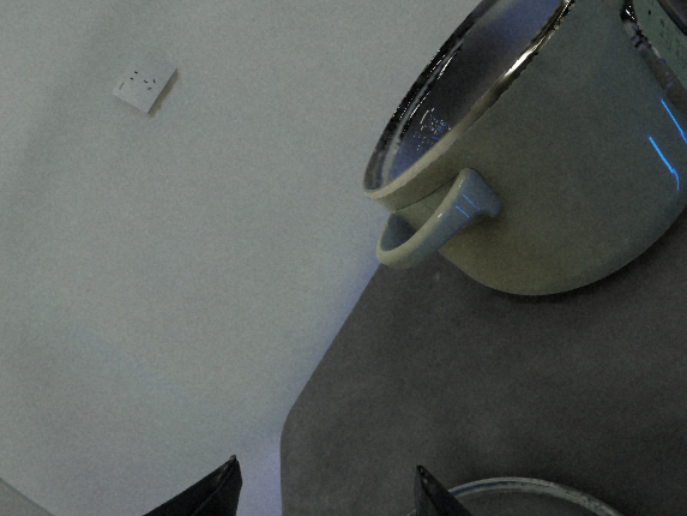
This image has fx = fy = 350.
[INFO] the point at (208, 465) rearward offset from the pale green pot near (615, 100): 0.474 metres
[INFO] the point at (38, 463) / the point at (540, 168) distance: 1.039 metres
[INFO] the point at (540, 168) depth from viewpoint: 0.122 metres
[INFO] measured depth of the point at (216, 414): 0.558 metres
[INFO] farther of the point at (398, 114) and the point at (38, 463): the point at (38, 463)
